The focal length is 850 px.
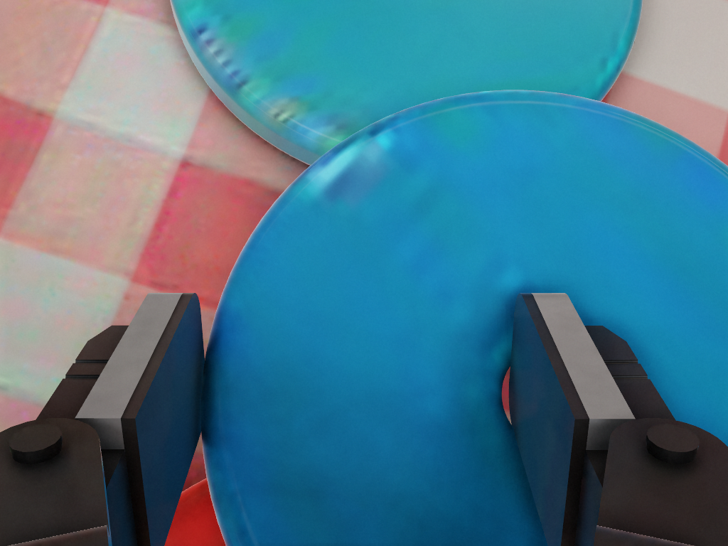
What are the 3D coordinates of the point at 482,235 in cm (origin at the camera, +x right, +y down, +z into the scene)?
(1.9, -0.6, 13.8)

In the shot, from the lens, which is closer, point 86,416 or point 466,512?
point 86,416

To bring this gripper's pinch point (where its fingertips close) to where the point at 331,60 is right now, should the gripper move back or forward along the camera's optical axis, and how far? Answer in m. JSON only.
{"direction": "forward", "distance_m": 0.066}

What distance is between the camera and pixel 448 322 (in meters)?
0.133

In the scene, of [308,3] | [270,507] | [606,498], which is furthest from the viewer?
[308,3]

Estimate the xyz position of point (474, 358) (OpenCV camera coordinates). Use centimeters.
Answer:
(1.7, 1.3, 13.2)

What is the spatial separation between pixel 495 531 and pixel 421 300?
36mm

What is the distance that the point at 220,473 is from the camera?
12.4 cm

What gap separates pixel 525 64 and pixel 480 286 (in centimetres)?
8.4

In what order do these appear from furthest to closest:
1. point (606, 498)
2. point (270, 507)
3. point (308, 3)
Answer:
1. point (308, 3)
2. point (270, 507)
3. point (606, 498)

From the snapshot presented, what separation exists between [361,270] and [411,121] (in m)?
0.027

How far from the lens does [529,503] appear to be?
0.127 meters

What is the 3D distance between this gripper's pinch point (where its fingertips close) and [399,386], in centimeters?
0.8

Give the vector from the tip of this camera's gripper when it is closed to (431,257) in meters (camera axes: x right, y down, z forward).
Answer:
(0.012, -0.016, 0.008)

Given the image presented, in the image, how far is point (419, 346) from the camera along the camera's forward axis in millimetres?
132

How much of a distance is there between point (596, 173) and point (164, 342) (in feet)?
0.252

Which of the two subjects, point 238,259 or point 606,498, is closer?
point 606,498

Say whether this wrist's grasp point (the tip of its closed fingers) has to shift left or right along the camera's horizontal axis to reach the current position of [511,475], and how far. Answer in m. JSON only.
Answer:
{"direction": "right", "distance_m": 0.023}

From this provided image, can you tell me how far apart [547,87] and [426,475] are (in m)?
0.107

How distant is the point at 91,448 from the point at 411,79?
5.15 inches

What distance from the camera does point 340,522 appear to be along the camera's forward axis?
0.123 m

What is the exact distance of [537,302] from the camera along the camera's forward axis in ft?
0.397

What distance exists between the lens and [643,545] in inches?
2.58

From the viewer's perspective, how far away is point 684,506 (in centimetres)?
7.8

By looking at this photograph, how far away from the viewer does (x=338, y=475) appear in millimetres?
125

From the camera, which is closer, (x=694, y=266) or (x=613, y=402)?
(x=613, y=402)

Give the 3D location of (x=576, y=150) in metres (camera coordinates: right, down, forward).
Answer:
(0.036, -0.021, 0.143)
